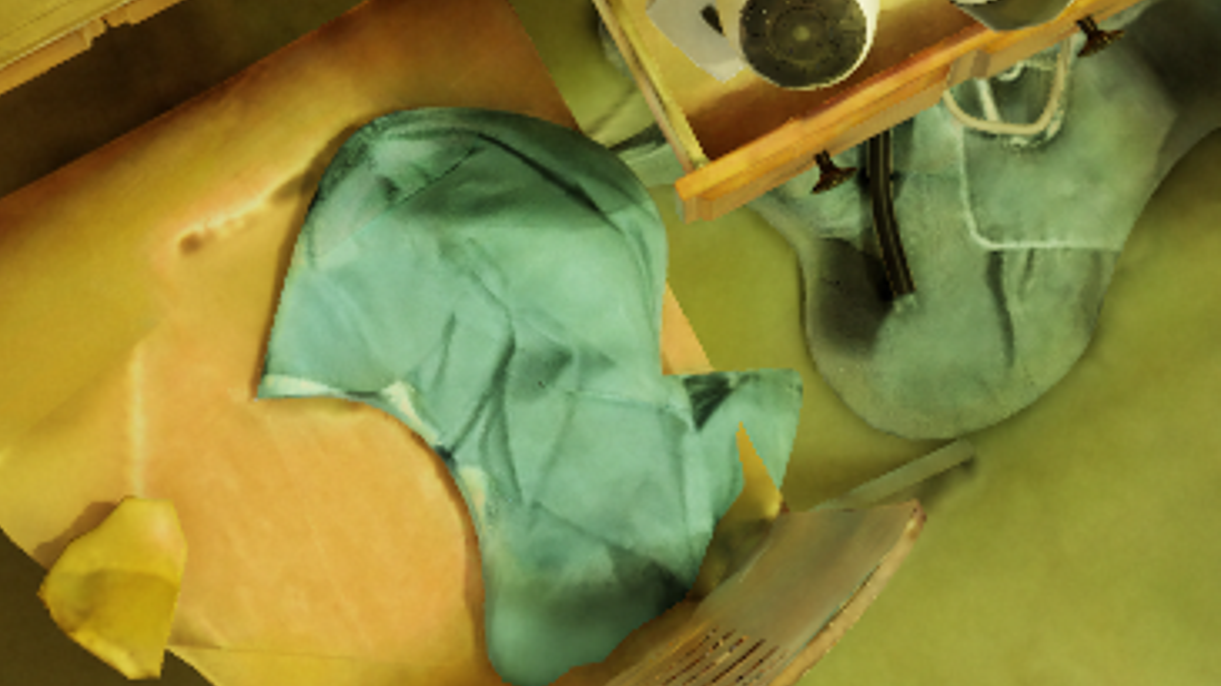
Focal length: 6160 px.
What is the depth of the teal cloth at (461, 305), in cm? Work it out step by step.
True size ≈ 35.7 cm
Edge pixels: (331, 157), (698, 574)
Size in the image = √((698 - 331)² + (574 - 157)²) = 555 px
Distance from the camera = focal length × true size / size in the image = 6160 × 35.7 / 555 = 396.2 cm
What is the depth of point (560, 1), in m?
4.428
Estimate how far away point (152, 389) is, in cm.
401.1
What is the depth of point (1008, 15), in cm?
331.2
